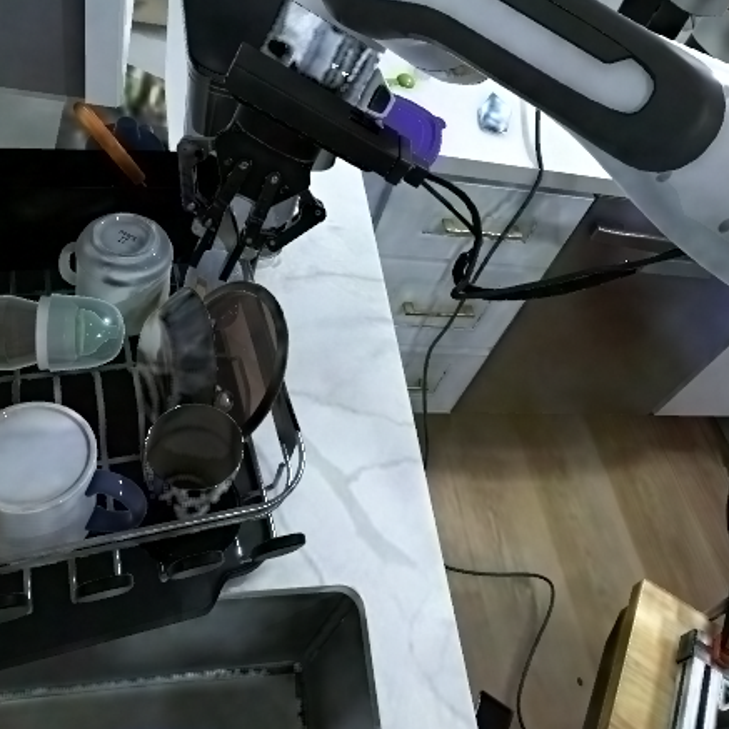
Measured from the camera, the surface at x=444, y=137 is 1.110 m away.
Measured from the camera, the surface at x=609, y=287 is 1.465 m away.
Measured from the camera, the surface at x=694, y=95 is 0.334 m away.
